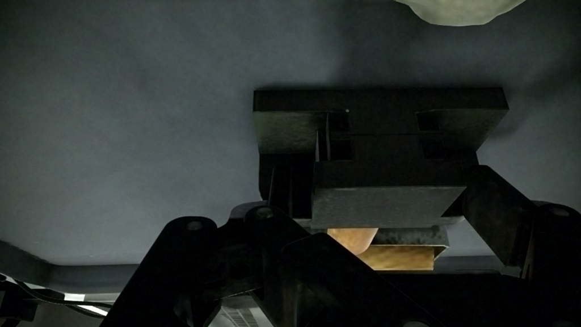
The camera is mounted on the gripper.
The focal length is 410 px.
The point at (8, 22) vs the point at (233, 254), which is nearer the lens?
The point at (233, 254).
How far off is the point at (419, 56) from whoever took this picture?
Roughly 150mm.
Tell me how far into the scene the point at (310, 121) sits, measured from the camera.
Roughly 166mm.
How far off is the point at (330, 108) from whoever took this picture?
Roughly 160mm.
Report the point-to-point distance between the point at (8, 22) and the point at (481, 97).
Roughly 170mm.
What's the camera depth reading for the point at (481, 97)?
Roughly 162mm.
Give the depth of the point at (353, 137) relative to the camera.
Roughly 154mm.
